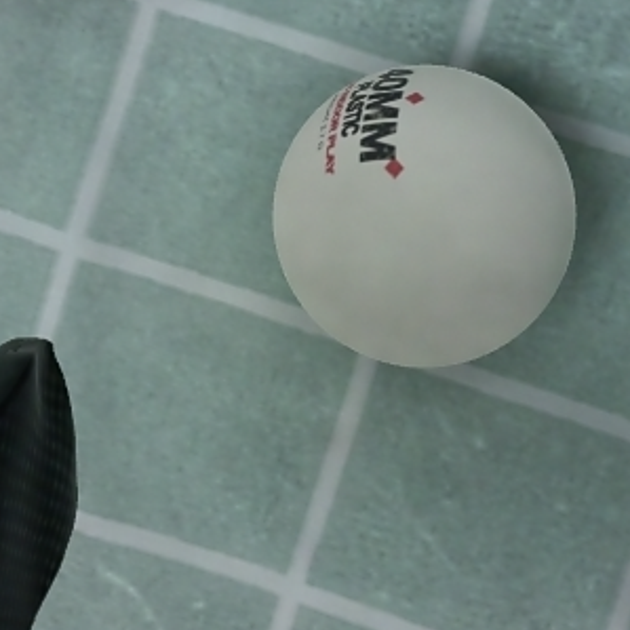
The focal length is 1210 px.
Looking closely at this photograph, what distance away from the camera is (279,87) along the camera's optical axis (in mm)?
180

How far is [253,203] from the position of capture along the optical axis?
0.599 feet

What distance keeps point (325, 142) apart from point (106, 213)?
1.93 inches

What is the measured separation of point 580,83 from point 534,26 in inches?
0.43

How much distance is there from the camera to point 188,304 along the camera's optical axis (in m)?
0.185

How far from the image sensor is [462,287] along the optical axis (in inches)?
5.63

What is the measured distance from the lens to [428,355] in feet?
0.498

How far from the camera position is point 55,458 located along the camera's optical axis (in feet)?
0.384

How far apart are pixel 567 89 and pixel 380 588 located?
8.0cm

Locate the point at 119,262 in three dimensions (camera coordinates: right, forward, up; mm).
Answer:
(-30, 185, 8)

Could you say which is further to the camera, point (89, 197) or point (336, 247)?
point (89, 197)

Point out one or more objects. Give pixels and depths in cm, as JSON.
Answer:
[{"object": "white table tennis ball", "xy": [405, 226], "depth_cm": 14.1}]

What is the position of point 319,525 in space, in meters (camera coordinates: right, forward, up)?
(0.001, 0.186, -0.032)

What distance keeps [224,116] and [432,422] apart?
5.6cm

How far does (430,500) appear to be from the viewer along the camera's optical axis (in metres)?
0.184

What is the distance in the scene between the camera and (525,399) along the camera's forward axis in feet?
0.591
